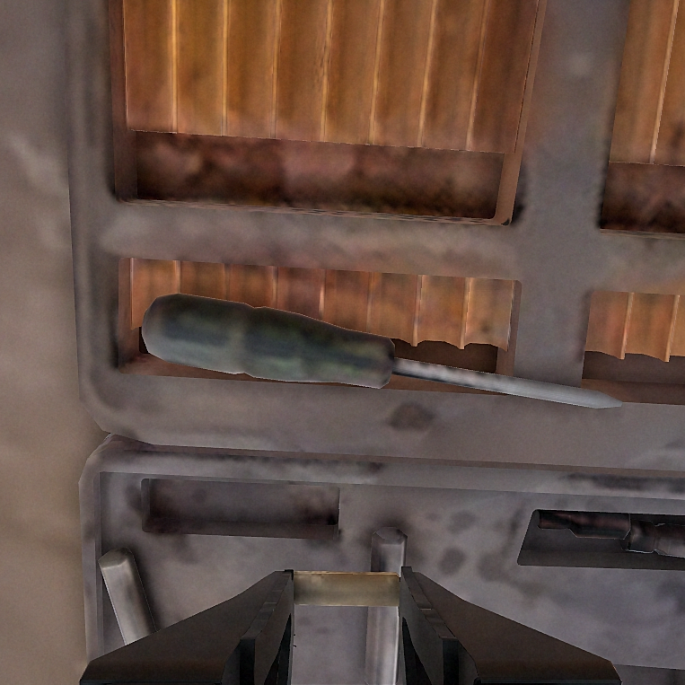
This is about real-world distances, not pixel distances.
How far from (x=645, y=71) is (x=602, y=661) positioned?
16.1 cm

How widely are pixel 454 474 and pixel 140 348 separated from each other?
10.5cm

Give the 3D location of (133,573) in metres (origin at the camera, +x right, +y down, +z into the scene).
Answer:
(-0.066, 0.073, 0.235)

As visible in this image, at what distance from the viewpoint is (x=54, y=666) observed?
0.268 m

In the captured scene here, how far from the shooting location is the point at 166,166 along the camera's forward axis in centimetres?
21.9

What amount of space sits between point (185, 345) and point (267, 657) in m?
0.090

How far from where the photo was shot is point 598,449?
0.217 metres

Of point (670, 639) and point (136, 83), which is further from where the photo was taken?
point (670, 639)

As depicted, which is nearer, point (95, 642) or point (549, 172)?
point (549, 172)

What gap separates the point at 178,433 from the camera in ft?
0.708

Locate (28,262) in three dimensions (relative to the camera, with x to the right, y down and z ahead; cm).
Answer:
(-9.8, -2.5, 23.2)

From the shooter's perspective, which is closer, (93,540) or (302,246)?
(302,246)

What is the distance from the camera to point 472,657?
111 millimetres

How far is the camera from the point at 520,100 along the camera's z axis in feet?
0.661

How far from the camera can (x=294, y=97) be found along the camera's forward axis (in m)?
0.208

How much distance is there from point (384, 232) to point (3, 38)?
12.6 cm

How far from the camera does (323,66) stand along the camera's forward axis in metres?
0.199
